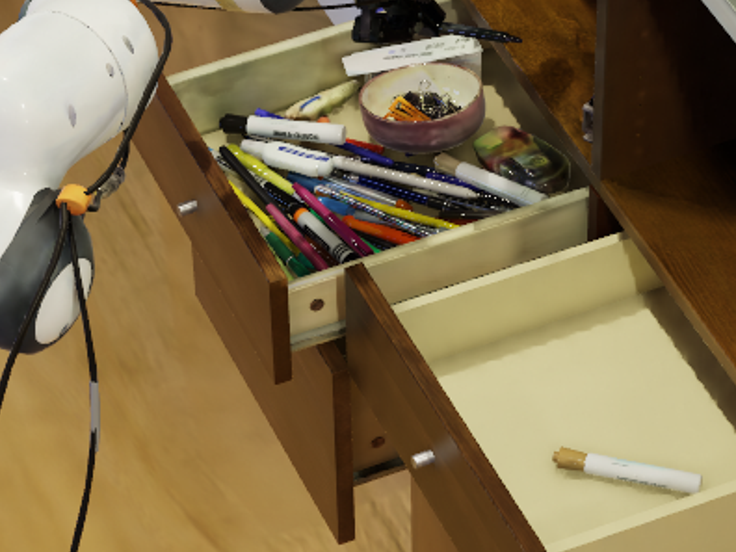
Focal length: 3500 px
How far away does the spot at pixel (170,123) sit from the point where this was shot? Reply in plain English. Relative to the camera, the spot at pixel (170,123) sits at a depth of 3.03 meters.
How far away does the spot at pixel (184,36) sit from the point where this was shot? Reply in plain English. Relative to the camera, the spot at pixel (184,36) sits at a depth of 4.78 meters.
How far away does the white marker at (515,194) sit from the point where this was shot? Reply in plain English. Relative to the camera, the white marker at (515,194) sits at a depth of 3.07 meters.
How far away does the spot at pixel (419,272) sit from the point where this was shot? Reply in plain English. Relative to the camera, the spot at pixel (419,272) sits at a depth of 2.98 meters.
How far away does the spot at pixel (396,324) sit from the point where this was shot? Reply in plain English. Relative to the camera, the spot at pixel (396,324) sits at a depth of 2.85 meters.
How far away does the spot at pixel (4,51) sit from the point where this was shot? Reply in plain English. Relative to the camera, the spot at pixel (4,51) sits at a depth of 2.51 meters.
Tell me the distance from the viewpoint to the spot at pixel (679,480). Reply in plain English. The distance between the lens and the spot at pixel (679,480) is 2.85 meters.
